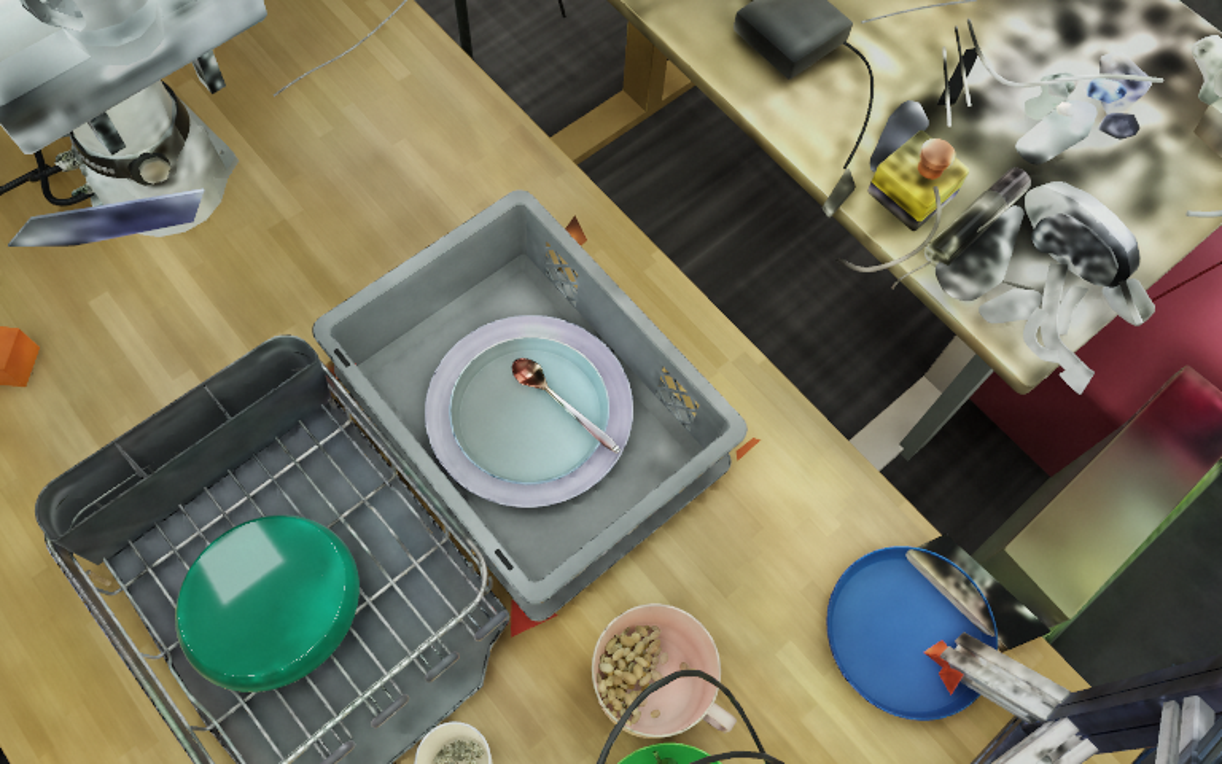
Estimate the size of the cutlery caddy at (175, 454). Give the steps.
True span ~ 31.1 cm
Edges: (50, 539), (319, 359)
Span in pixels = sqrt((319 - 50)**2 + (539 - 359)**2) = 324 px
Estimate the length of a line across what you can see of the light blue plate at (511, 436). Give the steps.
True span ~ 18.4 cm
Edges: (460, 375), (599, 445)
Span in pixels = sqrt((599 - 460)**2 + (445 - 375)**2) = 156 px
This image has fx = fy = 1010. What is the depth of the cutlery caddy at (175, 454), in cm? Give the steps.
Distance = focal length * true span / span in pixels = 1010 * 31.1 / 324 = 96.9 cm
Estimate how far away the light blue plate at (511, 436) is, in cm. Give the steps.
Distance = focal length * true span / span in pixels = 1010 * 18.4 / 156 = 119.1 cm
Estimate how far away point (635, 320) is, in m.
1.105
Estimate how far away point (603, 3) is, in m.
2.397
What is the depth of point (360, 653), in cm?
104.5
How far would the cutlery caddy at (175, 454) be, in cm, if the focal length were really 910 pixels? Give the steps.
Distance = focal length * true span / span in pixels = 910 * 31.1 / 324 = 87.3 cm
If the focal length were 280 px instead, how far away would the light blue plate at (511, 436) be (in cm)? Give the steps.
Distance = focal length * true span / span in pixels = 280 * 18.4 / 156 = 33.0 cm
